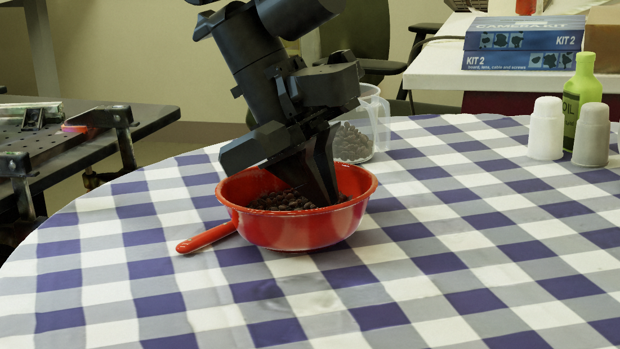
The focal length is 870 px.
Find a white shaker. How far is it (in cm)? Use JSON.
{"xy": [552, 113], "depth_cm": 103.3}
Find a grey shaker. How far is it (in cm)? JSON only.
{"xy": [585, 140], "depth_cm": 101.0}
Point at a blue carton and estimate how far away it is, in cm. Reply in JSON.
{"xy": [498, 63], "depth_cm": 150.9}
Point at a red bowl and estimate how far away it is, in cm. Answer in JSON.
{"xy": [279, 238], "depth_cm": 81.6}
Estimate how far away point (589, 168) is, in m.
1.018
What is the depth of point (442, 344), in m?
0.672
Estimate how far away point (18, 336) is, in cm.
72.5
